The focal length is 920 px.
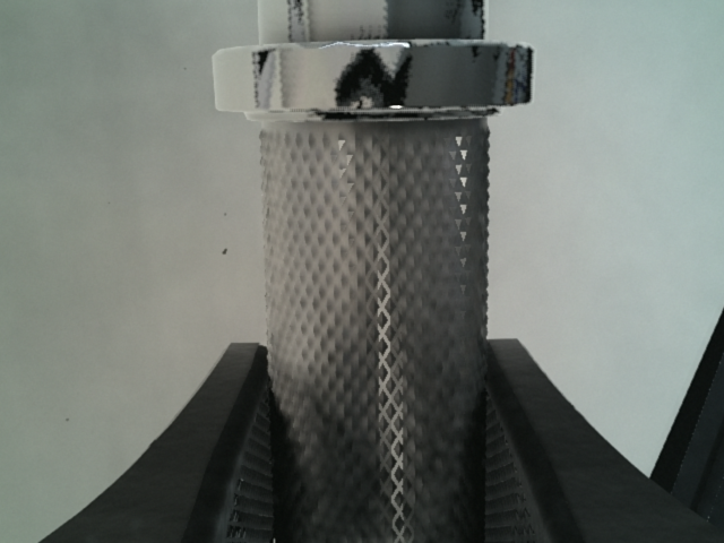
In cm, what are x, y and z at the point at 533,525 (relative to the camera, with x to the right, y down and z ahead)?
(1.7, 2.5, 9.1)

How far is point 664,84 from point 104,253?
0.568 ft

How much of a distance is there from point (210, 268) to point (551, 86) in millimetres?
109

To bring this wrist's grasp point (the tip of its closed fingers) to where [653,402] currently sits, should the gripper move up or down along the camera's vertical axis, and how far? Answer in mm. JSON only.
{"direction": "down", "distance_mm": 23}

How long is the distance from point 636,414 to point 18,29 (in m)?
0.21

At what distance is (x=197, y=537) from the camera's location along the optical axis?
82 mm

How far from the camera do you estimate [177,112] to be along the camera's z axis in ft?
0.64

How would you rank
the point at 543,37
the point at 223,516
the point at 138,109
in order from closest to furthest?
the point at 223,516 < the point at 138,109 < the point at 543,37

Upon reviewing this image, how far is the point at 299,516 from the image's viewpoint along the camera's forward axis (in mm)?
110

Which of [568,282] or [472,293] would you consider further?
[568,282]

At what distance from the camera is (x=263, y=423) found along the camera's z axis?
0.378 feet

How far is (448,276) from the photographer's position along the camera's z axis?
0.335ft

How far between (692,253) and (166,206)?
0.568 ft

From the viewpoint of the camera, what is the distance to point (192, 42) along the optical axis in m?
0.20

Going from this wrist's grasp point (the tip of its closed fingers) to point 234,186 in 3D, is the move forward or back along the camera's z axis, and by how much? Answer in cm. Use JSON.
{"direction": "forward", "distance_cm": 7.5}

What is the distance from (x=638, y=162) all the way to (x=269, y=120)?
196 mm

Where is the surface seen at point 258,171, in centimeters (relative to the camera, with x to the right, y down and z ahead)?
(-2.3, -2.3, 20.7)

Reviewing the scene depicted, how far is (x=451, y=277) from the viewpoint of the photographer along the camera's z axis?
0.10 metres

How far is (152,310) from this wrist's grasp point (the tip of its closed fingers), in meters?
0.08

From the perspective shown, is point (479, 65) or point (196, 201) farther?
point (196, 201)

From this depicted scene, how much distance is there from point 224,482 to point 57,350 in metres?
0.11

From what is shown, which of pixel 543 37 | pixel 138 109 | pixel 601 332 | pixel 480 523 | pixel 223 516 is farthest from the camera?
pixel 601 332

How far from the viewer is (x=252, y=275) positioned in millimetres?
210

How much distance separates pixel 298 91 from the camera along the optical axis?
9.3 cm

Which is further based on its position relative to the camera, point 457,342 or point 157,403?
point 157,403

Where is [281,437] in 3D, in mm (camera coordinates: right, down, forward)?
(-10, 20, 111)

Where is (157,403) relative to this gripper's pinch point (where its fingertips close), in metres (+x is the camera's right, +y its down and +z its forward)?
(-0.047, 0.011, 0.072)
